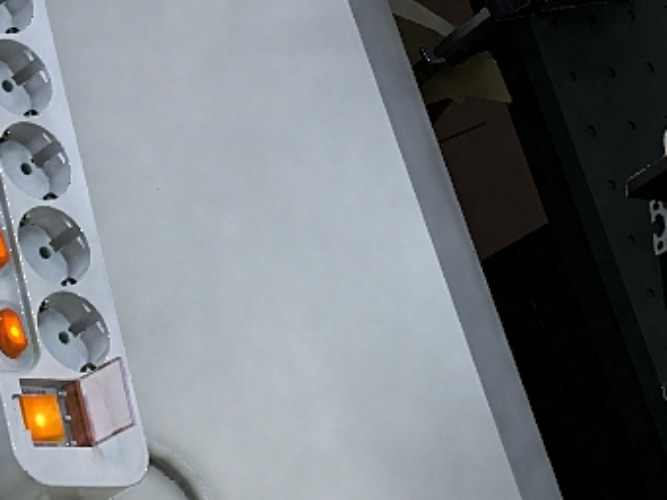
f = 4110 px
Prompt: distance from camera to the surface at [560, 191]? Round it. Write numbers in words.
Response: two hundred twelve centimetres

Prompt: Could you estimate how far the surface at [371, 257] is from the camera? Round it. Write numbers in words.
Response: two hundred three centimetres

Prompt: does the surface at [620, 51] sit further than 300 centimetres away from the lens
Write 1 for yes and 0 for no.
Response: 0

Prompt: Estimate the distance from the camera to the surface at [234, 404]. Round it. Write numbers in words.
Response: one hundred ninety-four centimetres

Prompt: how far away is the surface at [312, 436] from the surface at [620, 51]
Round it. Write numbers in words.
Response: thirty-one centimetres

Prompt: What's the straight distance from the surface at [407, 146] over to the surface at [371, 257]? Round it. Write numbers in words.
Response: seven centimetres

